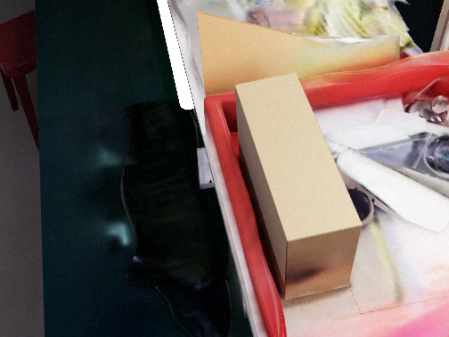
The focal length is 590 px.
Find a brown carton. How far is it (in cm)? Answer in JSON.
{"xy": [327, 225], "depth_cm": 50.4}
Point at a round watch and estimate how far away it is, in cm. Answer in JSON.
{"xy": [448, 157], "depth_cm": 62.7}
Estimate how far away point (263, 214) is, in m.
0.61
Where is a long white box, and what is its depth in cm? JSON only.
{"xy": [427, 213], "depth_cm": 62.5}
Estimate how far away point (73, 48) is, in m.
1.82
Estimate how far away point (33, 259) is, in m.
2.26
